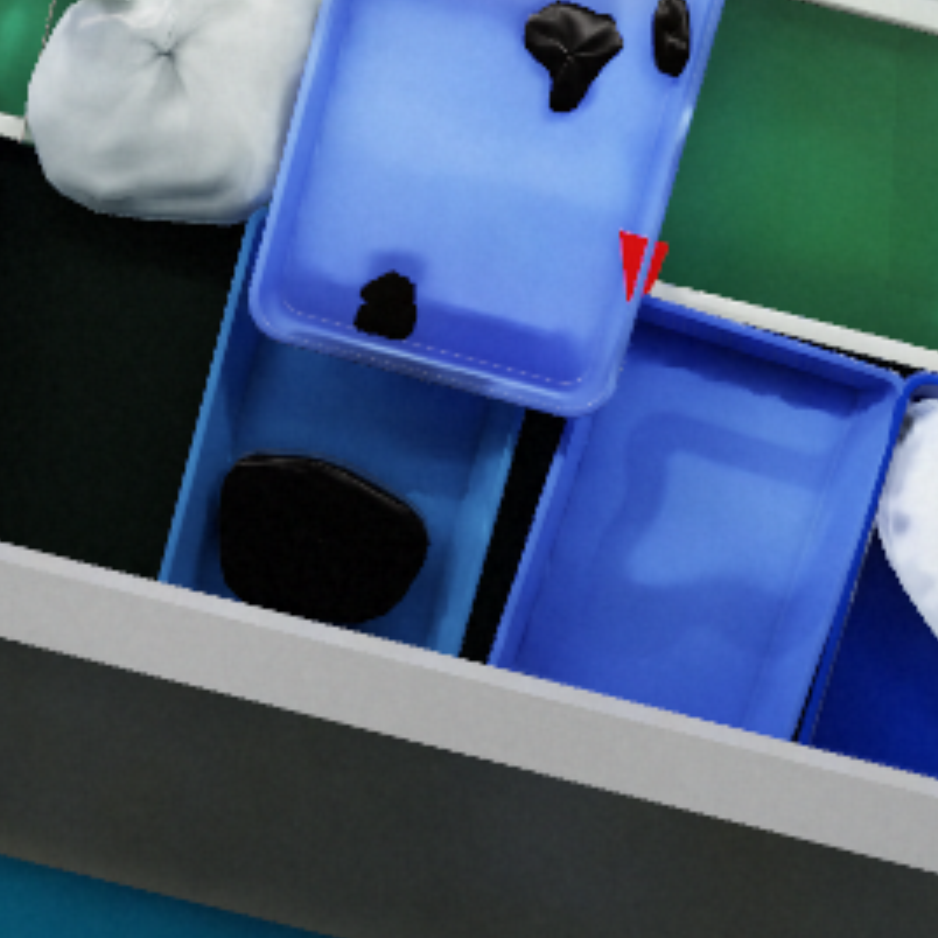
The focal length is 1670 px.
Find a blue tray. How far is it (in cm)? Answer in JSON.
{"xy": [530, 229], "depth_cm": 158.4}
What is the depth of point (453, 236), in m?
1.584
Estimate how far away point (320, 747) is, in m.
2.526
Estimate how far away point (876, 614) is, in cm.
170.8
